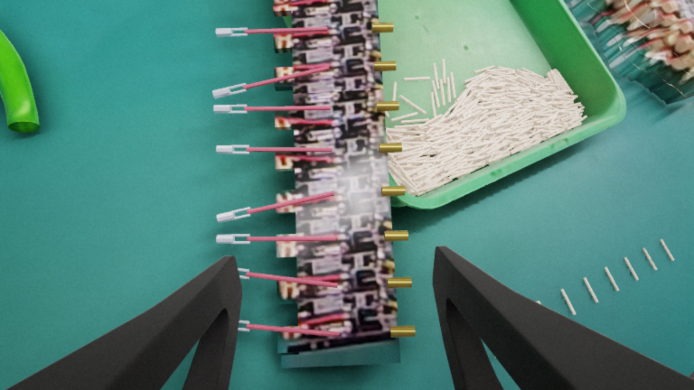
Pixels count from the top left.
Would the circuit board panel near (x=333, y=178) be more than 4 inches from the camera in this shot?
yes
Which is at a greater distance from the camera, pixel (x=319, y=144) or the stacked circuit board panels near (x=616, y=53)?
the stacked circuit board panels near (x=616, y=53)
Tell me the distance from the viewpoint to pixel (x=378, y=330). Give it in inches.
5.3 inches
how far apart pixel (x=360, y=322) and the circuit board panel near (x=333, y=178)
Give it in inches.
2.0 inches
